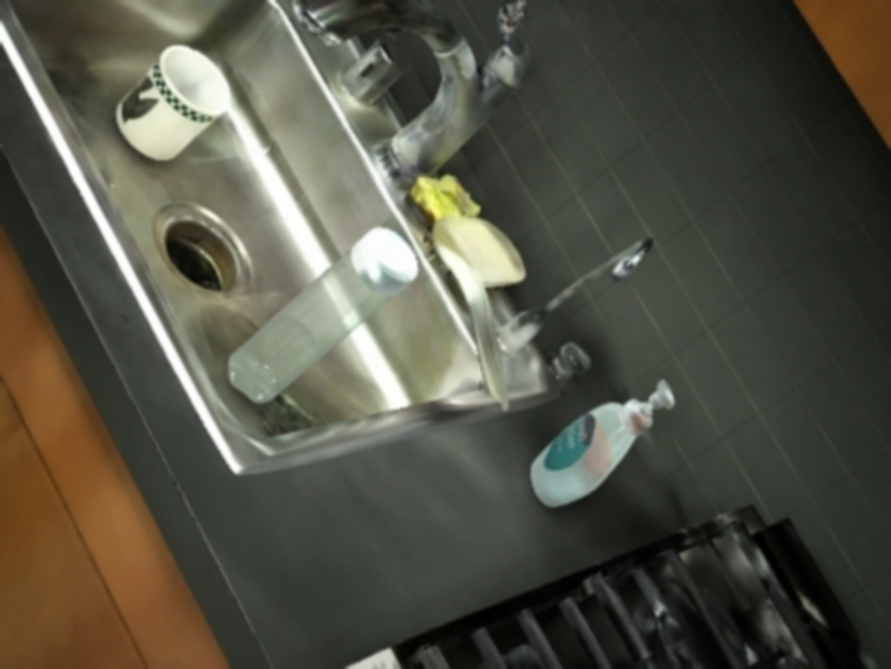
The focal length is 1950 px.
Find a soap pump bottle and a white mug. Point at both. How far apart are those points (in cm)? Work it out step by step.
Soap pump bottle: at (597, 438), depth ≈ 177.2 cm
White mug: at (167, 91), depth ≈ 184.9 cm
Offset across the image ≈ 51.6 cm
Depth offset = 184.9 - 177.2 = 7.7 cm
Total distance = sqrt(offset across the image^2 + depth offset^2) = sqrt(51.6^2 + 7.7^2) = 52.2 cm
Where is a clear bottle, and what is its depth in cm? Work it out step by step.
Location: (307, 321)
Opposite edges: (283, 308), (323, 355)
Size in the image = sqrt((323 - 283)^2 + (355 - 308)^2) = 62 px
Physical size ≈ 5.6 cm
Distance = focal length * physical size / size in the image = 1950 * 5.6 / 62 = 176.1 cm
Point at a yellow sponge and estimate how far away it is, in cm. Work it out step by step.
Location: (439, 192)
Opposite edges: (419, 220), (461, 186)
Size in the image = sqrt((461 - 419)^2 + (220 - 186)^2) = 54 px
Physical size ≈ 5.7 cm
Distance = focal length * physical size / size in the image = 1950 * 5.7 / 54 = 205.8 cm
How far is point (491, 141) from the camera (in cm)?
204.3
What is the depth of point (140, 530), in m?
1.575
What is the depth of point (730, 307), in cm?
189.9
